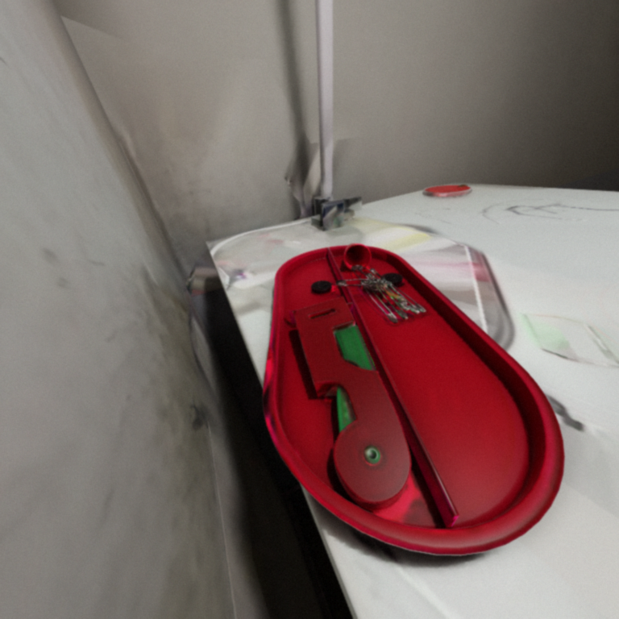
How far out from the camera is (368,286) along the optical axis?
0.117m

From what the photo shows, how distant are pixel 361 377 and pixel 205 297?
0.922ft

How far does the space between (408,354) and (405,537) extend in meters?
0.051

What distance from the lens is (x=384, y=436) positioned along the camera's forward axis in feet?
0.178

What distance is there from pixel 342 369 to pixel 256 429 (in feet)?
1.547

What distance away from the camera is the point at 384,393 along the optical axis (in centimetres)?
6.2

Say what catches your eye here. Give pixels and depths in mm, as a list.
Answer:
- red thimble (363,255): 147 mm
- round red disc (457,190): 276 mm

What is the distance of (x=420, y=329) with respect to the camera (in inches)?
3.65

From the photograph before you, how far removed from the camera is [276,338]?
0.291 feet

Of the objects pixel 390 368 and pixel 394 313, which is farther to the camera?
pixel 394 313

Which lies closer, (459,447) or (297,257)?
(459,447)

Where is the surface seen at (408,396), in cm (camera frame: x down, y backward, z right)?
(2.5, -6.9, 2.9)

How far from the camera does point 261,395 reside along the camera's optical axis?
0.431m

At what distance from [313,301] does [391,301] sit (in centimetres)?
3.7

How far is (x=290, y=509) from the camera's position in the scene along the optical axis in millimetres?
611

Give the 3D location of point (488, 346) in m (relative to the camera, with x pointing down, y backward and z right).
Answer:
(0.012, -0.075, 0.056)

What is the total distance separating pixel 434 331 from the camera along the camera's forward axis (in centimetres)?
9.1

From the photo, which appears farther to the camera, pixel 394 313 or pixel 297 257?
pixel 297 257
